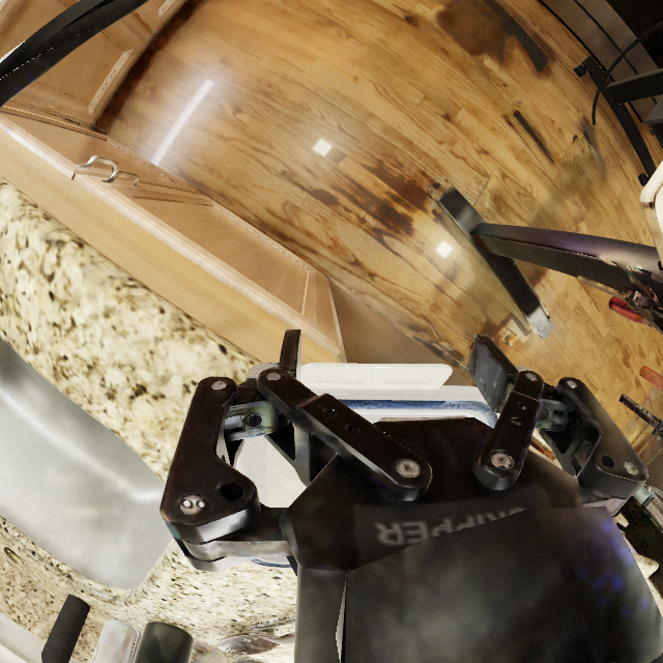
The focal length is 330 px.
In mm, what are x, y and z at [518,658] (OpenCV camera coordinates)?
(22, 39, 21)

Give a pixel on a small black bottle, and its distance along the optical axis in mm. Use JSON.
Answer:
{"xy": [81, 608], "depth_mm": 275}

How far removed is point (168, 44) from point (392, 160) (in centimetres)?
91.9

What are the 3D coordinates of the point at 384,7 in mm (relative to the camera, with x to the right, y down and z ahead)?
(186, -1128, 758)

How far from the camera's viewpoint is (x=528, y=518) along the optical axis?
38mm

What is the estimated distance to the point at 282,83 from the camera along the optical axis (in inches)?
33.61

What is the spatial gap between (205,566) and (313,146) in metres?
1.075

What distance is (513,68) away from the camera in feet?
2.732

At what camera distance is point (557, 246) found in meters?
0.538

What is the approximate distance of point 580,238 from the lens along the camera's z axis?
489mm

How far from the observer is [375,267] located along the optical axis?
41.97 inches

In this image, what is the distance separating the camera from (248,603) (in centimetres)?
25.9

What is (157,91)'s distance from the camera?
824 mm

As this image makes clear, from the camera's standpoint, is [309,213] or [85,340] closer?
[85,340]

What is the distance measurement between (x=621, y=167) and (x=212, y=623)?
1.914 metres

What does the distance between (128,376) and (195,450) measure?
0.411ft

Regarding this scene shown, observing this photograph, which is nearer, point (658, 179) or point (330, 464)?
point (330, 464)
